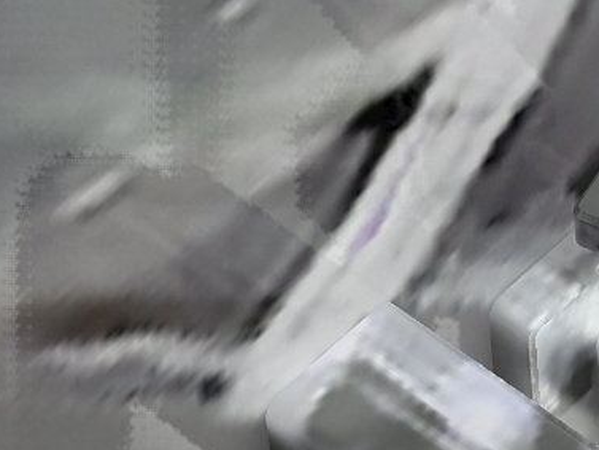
What depth does the camera see pixel (582, 334) at in mm? Tell me briefly.
Estimated at 696 mm.
does pixel (531, 294) sit further than 2000 mm away from the lens
no
What's the depth of pixel (591, 334) in this frame in mm? Tell me briefly.
Looks like 699 mm.
How far from the camera would you say pixel (555, 282) is in mm? Answer in a sentence.
Pixel (555, 282) sits about 689 mm away.
Tell me the distance from the viewpoint to pixel (582, 202). In mm, please. Tell me briefly.
Estimated at 669 mm.
What is the distance between pixel (521, 331) and pixel (582, 202), measured point to point in mm? Tell me briefly.
~26 mm
How far does the camera sit from pixel (521, 331) in mm? Answer in a sentence.
It's 685 mm away.
